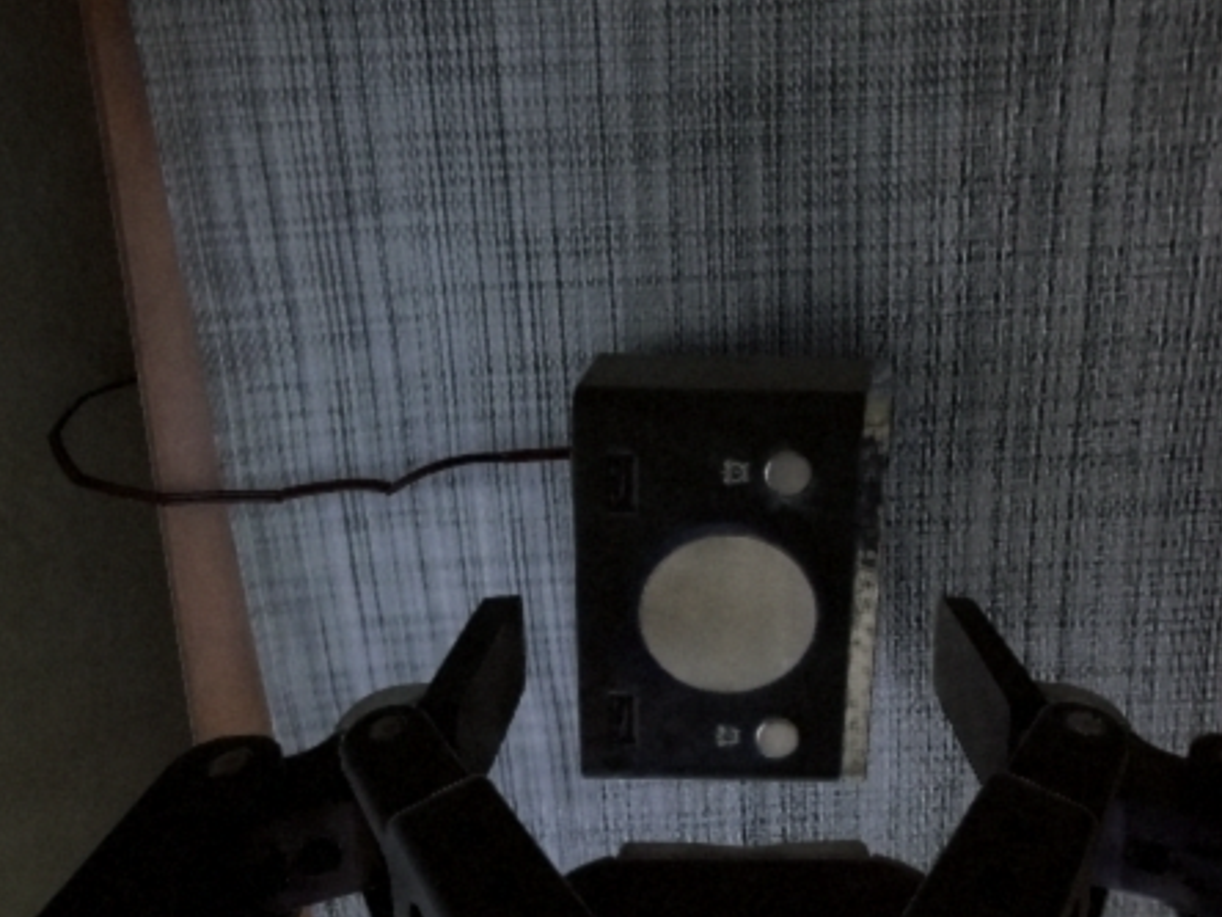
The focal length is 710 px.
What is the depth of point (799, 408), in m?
0.152
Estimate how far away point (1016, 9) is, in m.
0.194
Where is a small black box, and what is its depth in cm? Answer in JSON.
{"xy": [730, 557], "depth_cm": 15.4}
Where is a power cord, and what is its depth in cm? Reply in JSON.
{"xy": [163, 497], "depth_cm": 22.0}
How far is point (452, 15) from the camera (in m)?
0.194
